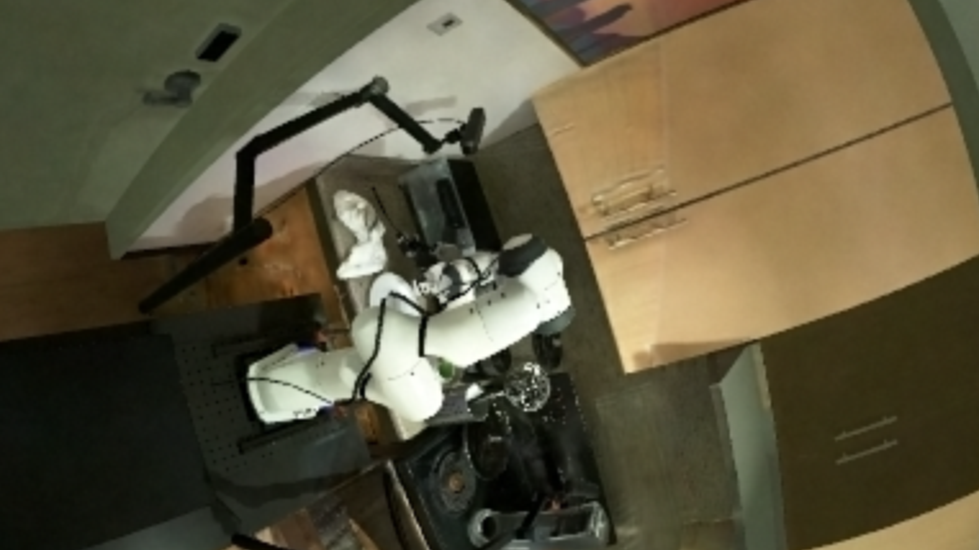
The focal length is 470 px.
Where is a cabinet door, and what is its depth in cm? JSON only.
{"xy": [872, 191], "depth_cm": 86.2}
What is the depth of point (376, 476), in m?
1.21
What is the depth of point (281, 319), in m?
1.13
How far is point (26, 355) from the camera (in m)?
0.52
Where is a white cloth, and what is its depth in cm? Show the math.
Pixel: (353, 212)
Opposite edges: (359, 195), (362, 274)
Span in pixels = sqrt((362 - 359)^2 + (274 - 195)^2) = 79 px
True span ≈ 23.2 cm
Depth = focal length * true span / span in pixels = 470 * 23.2 / 79 = 138.0 cm
